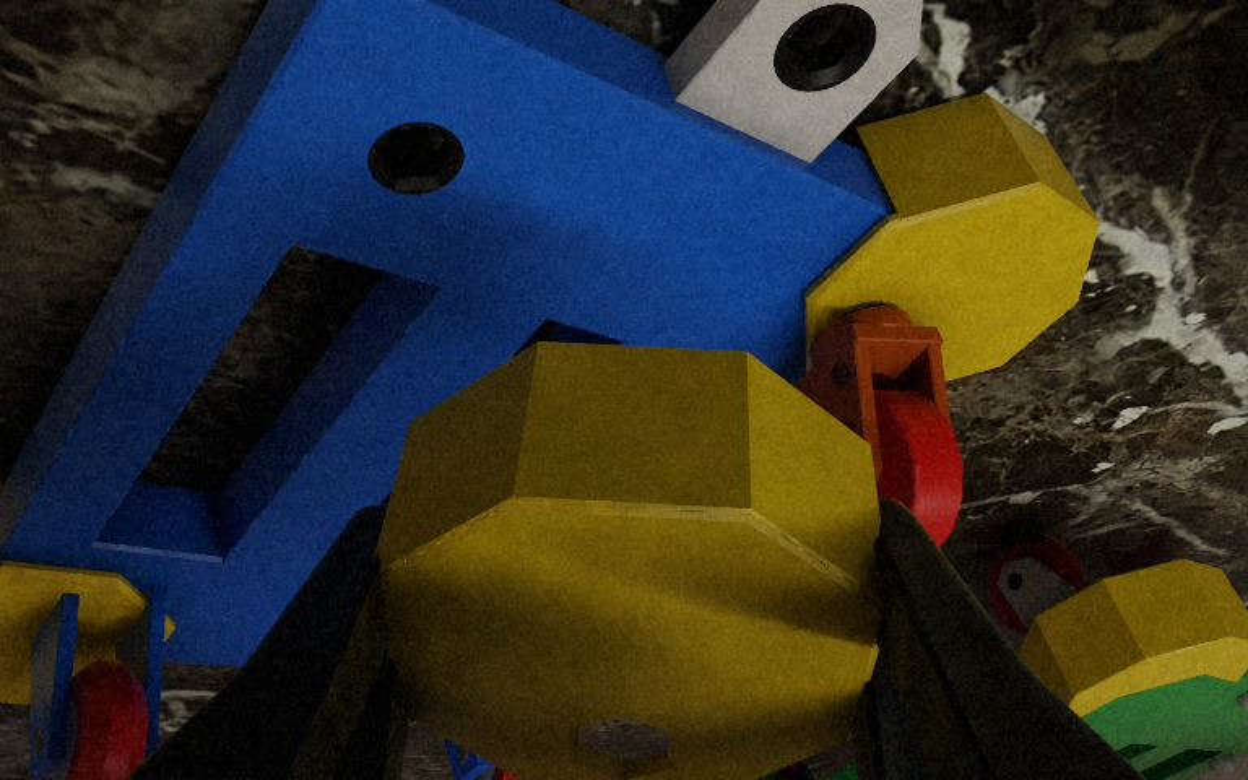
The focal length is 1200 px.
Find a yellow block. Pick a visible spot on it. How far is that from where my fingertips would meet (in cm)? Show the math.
Where the fingertips would meet: at (628, 545), depth ≈ 13.7 cm
Yellow block: at (515, 606), depth ≈ 12.1 cm
Ahead = object depth - fingertip depth = 12.1 - 13.7 = -1.6 cm
Right of the fingertips ≈ -1.1 cm
Down from the fingertips ≈ 0.4 cm
Total distance = √(ahead² + right² + down²) = √((-1.6)² + (-1.1)² + 0.4²) = 2.0 cm
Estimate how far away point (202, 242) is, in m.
0.165
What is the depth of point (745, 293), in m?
0.202
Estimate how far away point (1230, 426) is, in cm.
33.4
